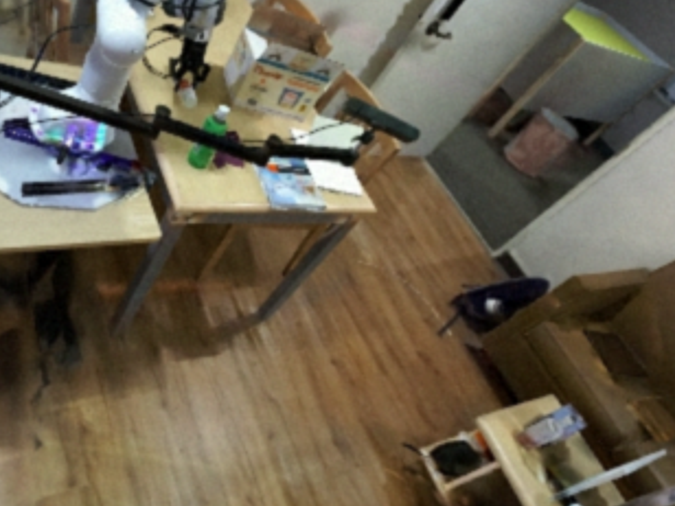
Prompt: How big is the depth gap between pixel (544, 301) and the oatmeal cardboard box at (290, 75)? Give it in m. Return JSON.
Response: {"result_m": 0.96}

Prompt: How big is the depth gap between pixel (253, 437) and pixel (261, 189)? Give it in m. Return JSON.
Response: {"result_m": 0.35}

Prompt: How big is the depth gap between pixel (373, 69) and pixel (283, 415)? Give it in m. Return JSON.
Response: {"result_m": 1.23}

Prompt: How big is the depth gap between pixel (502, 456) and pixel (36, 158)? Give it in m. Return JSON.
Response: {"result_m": 0.75}

